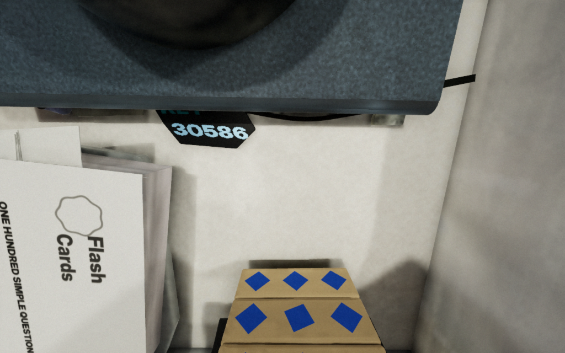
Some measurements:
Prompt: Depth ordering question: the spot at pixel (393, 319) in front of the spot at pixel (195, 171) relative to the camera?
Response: nope

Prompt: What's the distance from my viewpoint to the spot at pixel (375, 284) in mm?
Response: 115

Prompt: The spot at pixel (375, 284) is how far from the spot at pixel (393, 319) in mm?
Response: 31

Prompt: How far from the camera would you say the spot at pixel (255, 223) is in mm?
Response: 105

